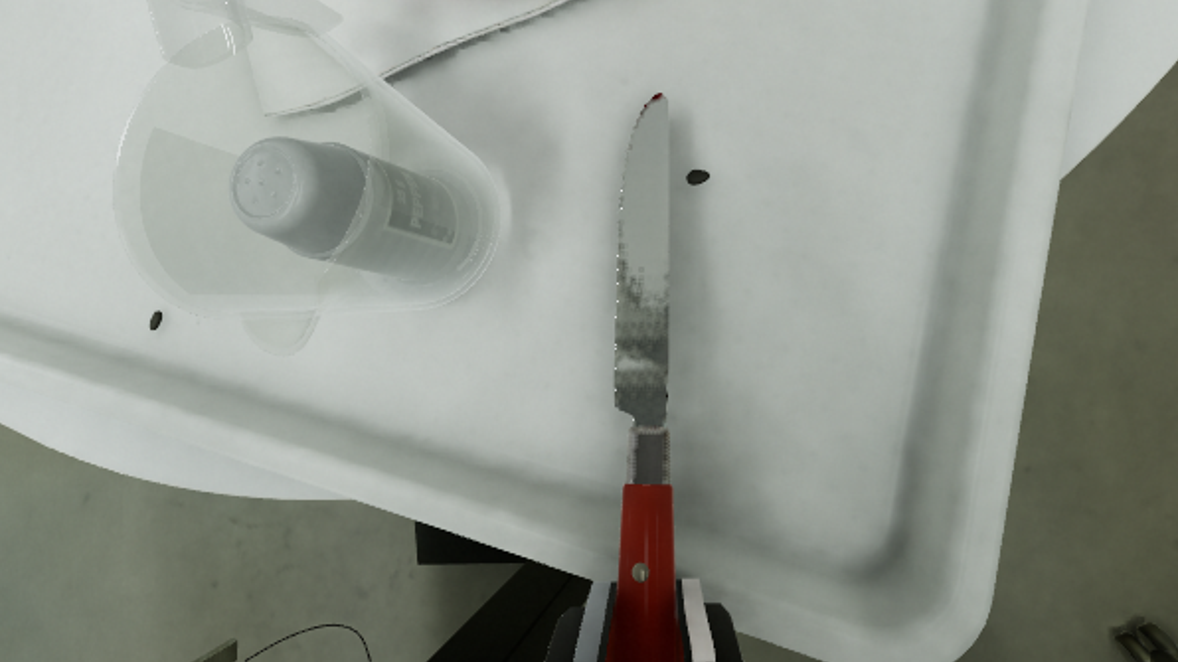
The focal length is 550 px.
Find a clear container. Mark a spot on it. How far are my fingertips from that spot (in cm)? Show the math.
Where the fingertips would meet: at (645, 611), depth: about 14.9 cm
Clear container: at (255, 91), depth: about 17.0 cm
Forward = object depth - fingertip depth = 17.0 - 14.9 = 2.1 cm
Right of the fingertips: about -12.1 cm
Down from the fingertips: about -14.8 cm
Total distance = sqrt(forward^2 + right^2 + down^2) = sqrt(2.1^2 + (-12.1)^2 + (-14.8)^2) = 19.2 cm
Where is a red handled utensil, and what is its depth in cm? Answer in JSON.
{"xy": [639, 585], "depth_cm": 13.9}
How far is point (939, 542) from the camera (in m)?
0.161
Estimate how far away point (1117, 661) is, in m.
0.769
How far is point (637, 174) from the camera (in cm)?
18.2
